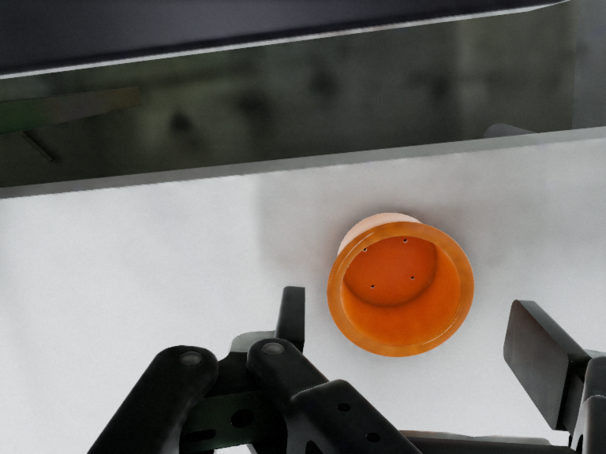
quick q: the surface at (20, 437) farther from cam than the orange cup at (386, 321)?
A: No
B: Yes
B: Yes

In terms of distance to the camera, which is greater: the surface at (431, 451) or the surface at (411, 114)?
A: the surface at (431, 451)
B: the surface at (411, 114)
B: the surface at (411, 114)

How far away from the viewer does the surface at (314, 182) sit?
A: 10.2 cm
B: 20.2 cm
B: 20.2 cm

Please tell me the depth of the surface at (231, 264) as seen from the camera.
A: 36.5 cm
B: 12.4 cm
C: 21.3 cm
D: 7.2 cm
C: 21.3 cm

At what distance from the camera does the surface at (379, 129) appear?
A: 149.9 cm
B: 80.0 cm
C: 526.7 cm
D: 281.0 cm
B: 80.0 cm

